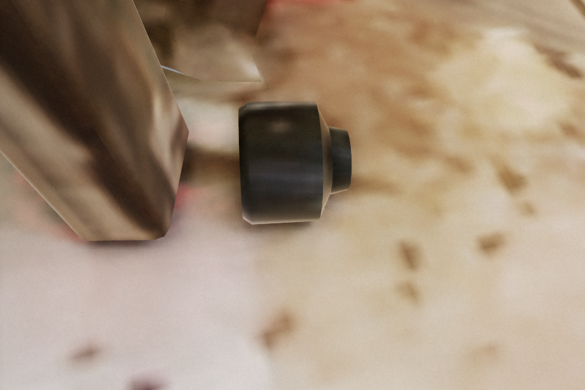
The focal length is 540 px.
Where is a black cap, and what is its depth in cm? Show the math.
Pixel: (278, 143)
Endpoints: (293, 101), (297, 221)
Span in the image = sqrt((297 - 293)^2 + (221 - 101)^2) = 120 px
Actual span: about 3.0 cm
Depth = focal length * actual span / span in the image = 540 * 3.0 / 120 = 13.5 cm
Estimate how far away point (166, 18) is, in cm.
16.2
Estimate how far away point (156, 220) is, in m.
0.124
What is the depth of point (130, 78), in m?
0.110
